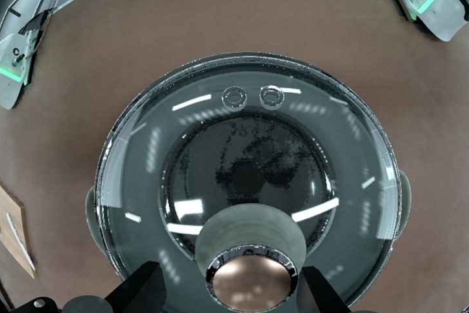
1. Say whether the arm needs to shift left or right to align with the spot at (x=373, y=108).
Right
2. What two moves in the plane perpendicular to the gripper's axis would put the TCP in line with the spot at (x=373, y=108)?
20.4 cm to the right and 12.1 cm up
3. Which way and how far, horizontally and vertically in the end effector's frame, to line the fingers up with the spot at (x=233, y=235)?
0.2 cm to the right and 2.1 cm up
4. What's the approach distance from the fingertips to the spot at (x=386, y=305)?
Approximately 18.2 cm
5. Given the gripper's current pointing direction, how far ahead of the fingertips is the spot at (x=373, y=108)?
Approximately 18.8 cm
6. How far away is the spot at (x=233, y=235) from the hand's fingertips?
Approximately 2.3 cm
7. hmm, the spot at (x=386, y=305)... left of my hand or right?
Right
